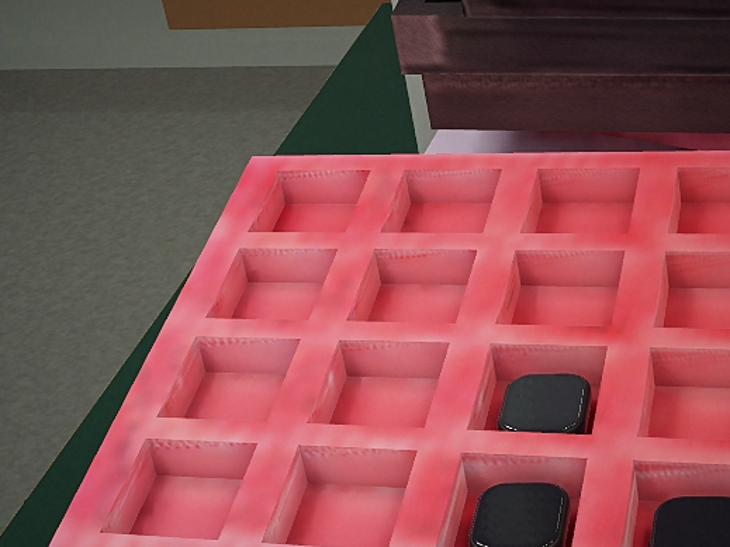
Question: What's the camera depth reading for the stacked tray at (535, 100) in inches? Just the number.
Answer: 43.5

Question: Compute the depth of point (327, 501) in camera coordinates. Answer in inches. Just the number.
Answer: 32.2

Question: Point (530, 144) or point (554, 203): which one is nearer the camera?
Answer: point (554, 203)

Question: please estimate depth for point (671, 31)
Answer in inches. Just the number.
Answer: 41.2

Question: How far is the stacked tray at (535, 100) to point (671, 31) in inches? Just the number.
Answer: 3.8

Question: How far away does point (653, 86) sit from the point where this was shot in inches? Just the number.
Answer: 42.2

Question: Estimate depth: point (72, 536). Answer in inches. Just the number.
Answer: 31.2

